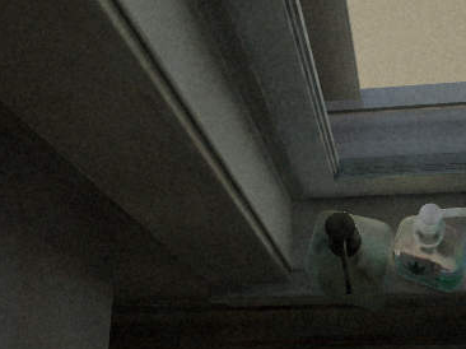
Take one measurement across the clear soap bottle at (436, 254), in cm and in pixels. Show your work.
Physical span ≈ 7.0 cm
Edge pixels: (395, 243), (465, 263)
Span in pixels = √((465 − 395)² + (263 − 243)²) = 73 px
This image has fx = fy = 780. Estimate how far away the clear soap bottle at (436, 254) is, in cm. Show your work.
Depth = focal length × physical span ÷ span in pixels = 780 × 7.0 ÷ 73 = 74.8 cm
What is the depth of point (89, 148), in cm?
48.2
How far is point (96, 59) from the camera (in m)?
0.375
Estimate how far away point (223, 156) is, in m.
0.537
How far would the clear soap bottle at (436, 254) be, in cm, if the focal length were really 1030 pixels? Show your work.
Depth = focal length × physical span ÷ span in pixels = 1030 × 7.0 ÷ 73 = 98.8 cm
